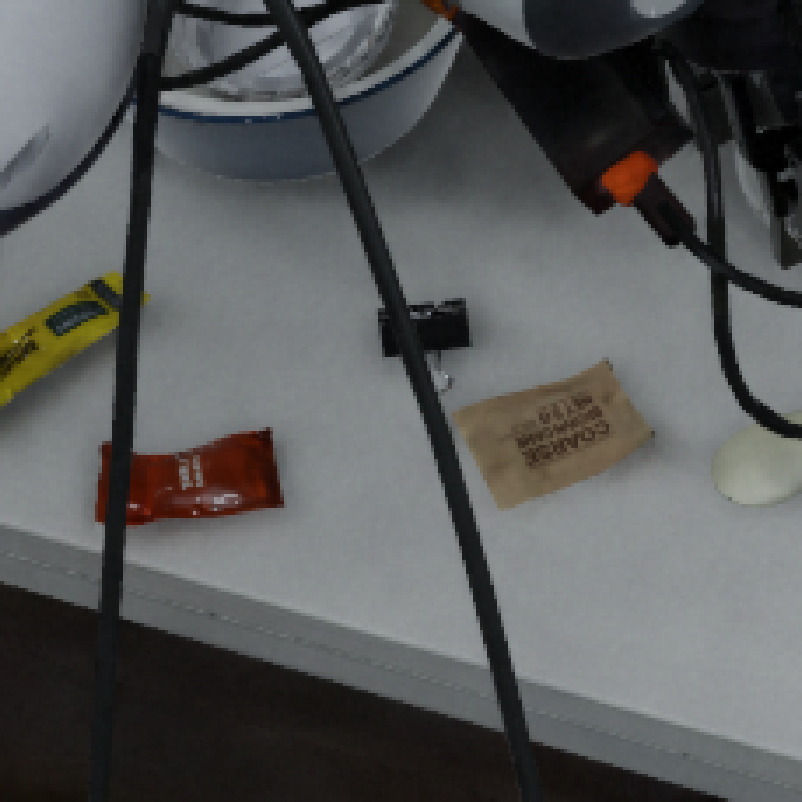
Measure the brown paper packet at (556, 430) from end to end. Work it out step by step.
Physical size ≈ 6.0 cm
Edges: (476, 462), (630, 401)
Apparent size = √((630 − 476)² + (462 − 401)²) = 166 px
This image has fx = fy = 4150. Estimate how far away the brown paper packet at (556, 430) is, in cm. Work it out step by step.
Depth = focal length × physical size / apparent size = 4150 × 6.0 / 166 = 150.0 cm
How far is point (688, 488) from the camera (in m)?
1.483
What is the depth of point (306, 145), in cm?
155.5
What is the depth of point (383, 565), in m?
1.468
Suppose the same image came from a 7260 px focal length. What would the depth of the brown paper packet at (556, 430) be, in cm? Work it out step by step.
Depth = focal length × physical size / apparent size = 7260 × 6.0 / 166 = 262.4 cm
